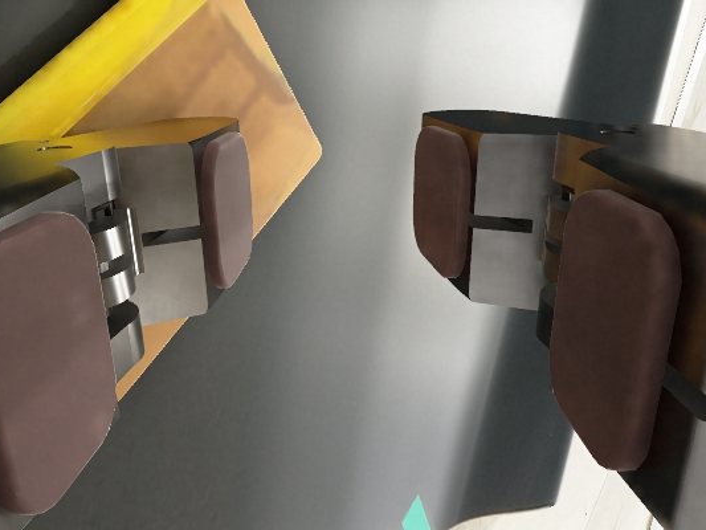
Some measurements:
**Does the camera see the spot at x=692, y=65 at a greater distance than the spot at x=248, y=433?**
yes

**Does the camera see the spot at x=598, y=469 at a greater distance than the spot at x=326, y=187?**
yes

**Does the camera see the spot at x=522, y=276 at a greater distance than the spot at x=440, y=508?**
no

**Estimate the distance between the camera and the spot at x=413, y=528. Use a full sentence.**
From the lens, the spot at x=413, y=528 is about 303 millimetres away.

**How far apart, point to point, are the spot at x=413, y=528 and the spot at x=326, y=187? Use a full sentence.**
From the spot at x=413, y=528 to the spot at x=326, y=187 it is 199 millimetres.

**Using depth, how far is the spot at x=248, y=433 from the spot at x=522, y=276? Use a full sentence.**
The spot at x=248, y=433 and the spot at x=522, y=276 sit about 118 millimetres from each other.

